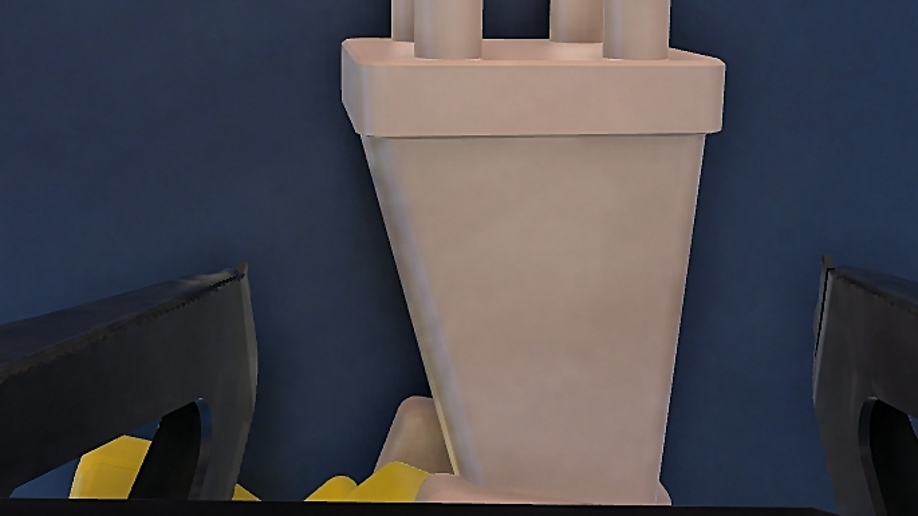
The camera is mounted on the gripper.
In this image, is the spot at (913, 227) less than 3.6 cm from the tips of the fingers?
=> no
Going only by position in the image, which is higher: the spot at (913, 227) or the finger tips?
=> the spot at (913, 227)
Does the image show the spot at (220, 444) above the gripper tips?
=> no
